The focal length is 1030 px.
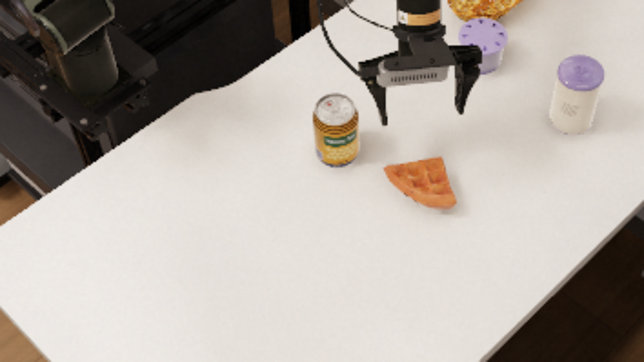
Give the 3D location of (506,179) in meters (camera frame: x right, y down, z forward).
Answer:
(0.262, -0.003, 1.445)

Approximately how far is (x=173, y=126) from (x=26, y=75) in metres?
0.23

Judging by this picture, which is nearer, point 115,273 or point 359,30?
point 115,273

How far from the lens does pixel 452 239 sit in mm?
1387

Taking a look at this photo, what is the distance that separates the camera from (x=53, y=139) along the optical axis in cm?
218.3

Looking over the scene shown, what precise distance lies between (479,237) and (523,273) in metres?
0.08

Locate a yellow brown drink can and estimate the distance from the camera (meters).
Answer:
[332, 144], 1.425 meters

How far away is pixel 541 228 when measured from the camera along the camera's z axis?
1.39 meters

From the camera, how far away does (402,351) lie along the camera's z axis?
1.29 metres

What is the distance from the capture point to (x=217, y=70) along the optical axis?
6.692ft

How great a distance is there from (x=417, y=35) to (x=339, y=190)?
27.1 centimetres

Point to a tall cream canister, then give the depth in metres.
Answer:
(579,111), 1.438 metres

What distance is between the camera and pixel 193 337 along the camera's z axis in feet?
4.31

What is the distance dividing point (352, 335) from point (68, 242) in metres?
0.41

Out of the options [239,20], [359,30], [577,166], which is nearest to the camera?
[577,166]

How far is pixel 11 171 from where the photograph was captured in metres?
2.34

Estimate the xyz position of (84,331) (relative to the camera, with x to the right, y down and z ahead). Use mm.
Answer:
(-300, 191, 1327)

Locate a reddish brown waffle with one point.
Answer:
[437,188]

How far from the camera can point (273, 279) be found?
1.36 metres

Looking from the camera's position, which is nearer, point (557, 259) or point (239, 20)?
point (557, 259)
